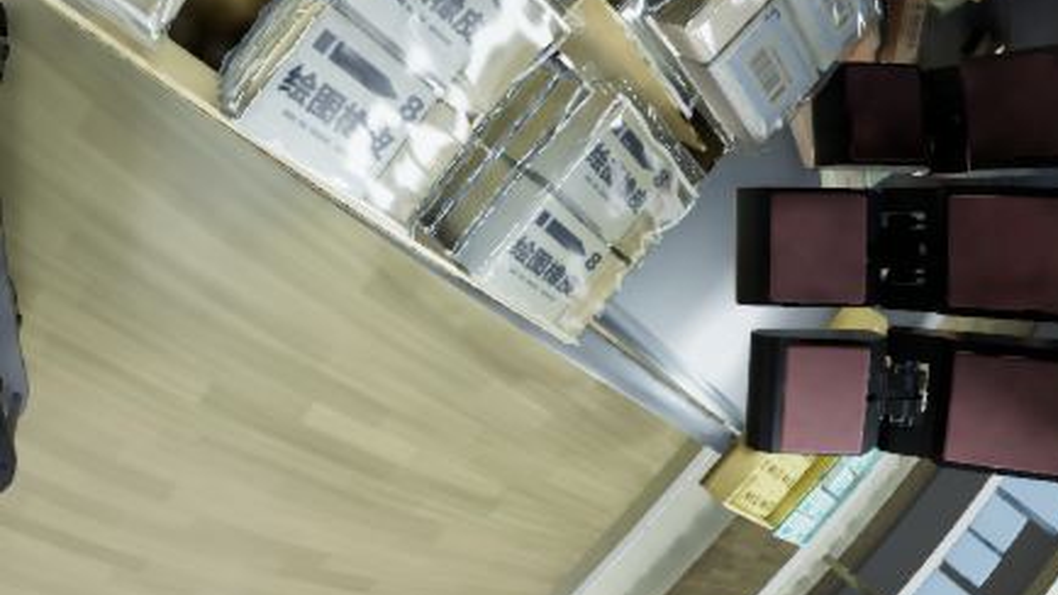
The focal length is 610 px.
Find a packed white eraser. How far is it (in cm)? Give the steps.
Position in the image: (581, 193)
Edges: (508, 304), (661, 117)
Size in pixels = sqrt((661 - 508)**2 + (304 - 117)**2) = 242 px
True size ~ 5.5 cm
Distance from the camera = focal length * true size / size in pixels = 610 * 5.5 / 242 = 13.9 cm
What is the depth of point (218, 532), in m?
1.178
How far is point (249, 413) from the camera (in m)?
1.110
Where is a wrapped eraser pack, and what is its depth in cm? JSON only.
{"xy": [803, 20], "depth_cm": 11.6}
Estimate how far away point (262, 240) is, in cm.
97.0
